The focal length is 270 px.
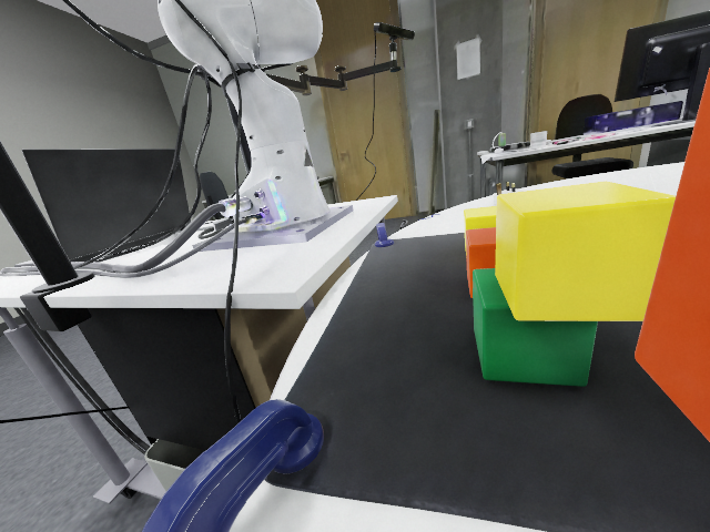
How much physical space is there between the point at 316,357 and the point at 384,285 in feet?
0.40

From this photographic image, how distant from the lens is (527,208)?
0.363 feet

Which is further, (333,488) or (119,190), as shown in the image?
(119,190)

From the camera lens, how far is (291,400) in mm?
170

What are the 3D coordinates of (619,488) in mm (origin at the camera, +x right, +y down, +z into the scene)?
(100, 84, 103)

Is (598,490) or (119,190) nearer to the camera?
(598,490)

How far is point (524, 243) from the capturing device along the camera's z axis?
10.9cm

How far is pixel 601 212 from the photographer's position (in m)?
0.10

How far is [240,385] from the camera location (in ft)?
1.49

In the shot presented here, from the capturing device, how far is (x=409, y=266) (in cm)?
33.4

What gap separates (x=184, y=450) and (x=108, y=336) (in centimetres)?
38.3

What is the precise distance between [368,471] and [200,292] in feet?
0.86

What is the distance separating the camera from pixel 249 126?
1.549 ft

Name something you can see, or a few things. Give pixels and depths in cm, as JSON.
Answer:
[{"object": "blue clamp", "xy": [264, 440], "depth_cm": 12.3}]

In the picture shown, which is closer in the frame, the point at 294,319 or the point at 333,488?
the point at 333,488

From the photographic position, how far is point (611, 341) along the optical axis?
169 millimetres

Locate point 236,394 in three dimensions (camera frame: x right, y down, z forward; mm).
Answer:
(-203, 220, 467)
